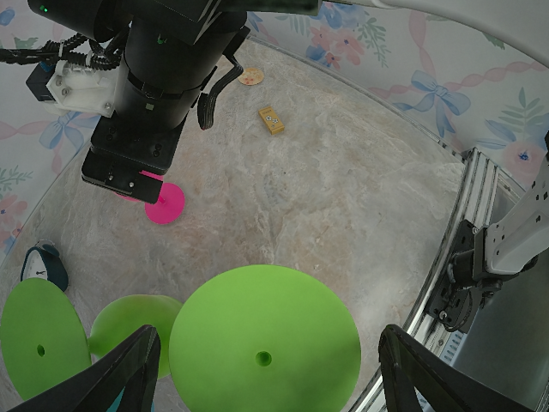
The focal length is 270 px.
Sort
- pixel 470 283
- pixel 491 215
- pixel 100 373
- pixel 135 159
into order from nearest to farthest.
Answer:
pixel 100 373
pixel 135 159
pixel 470 283
pixel 491 215

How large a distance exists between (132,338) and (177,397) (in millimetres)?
368

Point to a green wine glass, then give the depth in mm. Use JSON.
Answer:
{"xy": [284, 312], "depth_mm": 96}

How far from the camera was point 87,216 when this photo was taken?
41.7 cm

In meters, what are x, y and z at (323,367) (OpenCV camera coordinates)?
(0.019, 0.061, 0.088)

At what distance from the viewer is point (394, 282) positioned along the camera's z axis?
1.308 ft

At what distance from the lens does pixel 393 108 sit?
1.763ft

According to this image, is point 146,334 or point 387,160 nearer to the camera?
point 146,334

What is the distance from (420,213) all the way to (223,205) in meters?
0.353

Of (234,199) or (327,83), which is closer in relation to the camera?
(234,199)

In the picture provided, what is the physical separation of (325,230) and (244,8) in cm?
37.8

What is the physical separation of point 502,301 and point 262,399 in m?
0.571

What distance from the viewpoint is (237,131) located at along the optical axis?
48.3 centimetres

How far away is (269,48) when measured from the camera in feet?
1.881

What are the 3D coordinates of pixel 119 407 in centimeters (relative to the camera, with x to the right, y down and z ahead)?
(-5.7, 7.4, 6.7)

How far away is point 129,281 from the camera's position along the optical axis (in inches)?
15.12

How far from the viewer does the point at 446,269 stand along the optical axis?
1.290ft

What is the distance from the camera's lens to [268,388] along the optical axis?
86 millimetres
